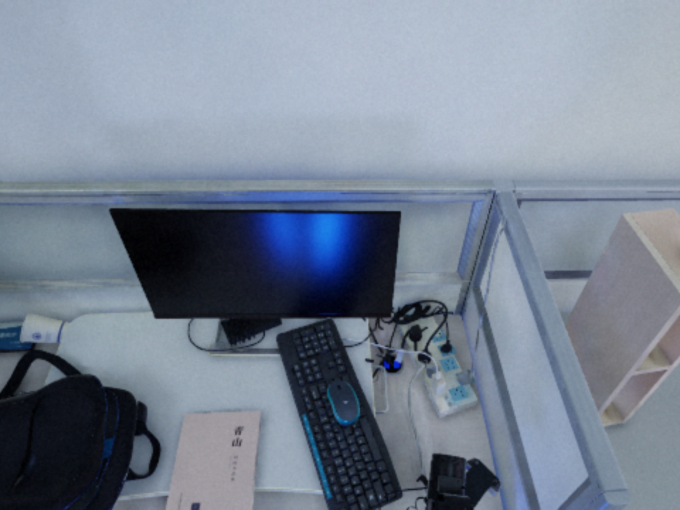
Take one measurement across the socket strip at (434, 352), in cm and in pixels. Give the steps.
Physical size ≈ 26.3 cm
Opposite edges: (419, 318), (461, 410)
Apparent size = √((461 − 419)² + (410 − 318)²) = 101 px
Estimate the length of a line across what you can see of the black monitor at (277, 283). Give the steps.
Physical size ≈ 54.6 cm
Opposite edges: (140, 282), (395, 284)
Apparent size = √((395 − 140)² + (284 − 282)²) = 255 px
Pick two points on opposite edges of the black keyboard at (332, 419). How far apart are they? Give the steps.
Physical size ≈ 15.1 cm
Opposite edges: (303, 429), (370, 408)
Apparent size = √((370 − 303)² + (429 − 408)²) = 70 px
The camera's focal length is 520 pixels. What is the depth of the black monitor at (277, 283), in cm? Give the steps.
Distance from the camera = focal length × physical size ÷ apparent size = 520 × 54.6 ÷ 255 = 111.3 cm
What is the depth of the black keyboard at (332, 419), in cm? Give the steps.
Distance from the camera = focal length × physical size ÷ apparent size = 520 × 15.1 ÷ 70 = 112.2 cm
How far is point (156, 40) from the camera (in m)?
0.867
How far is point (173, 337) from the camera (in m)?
1.255
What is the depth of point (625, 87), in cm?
99.4
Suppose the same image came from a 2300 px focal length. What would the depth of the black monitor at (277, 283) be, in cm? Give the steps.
Distance from the camera = focal length × physical size ÷ apparent size = 2300 × 54.6 ÷ 255 = 492.5 cm
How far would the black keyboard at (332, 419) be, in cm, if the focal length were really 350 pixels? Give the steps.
Distance from the camera = focal length × physical size ÷ apparent size = 350 × 15.1 ÷ 70 = 75.5 cm
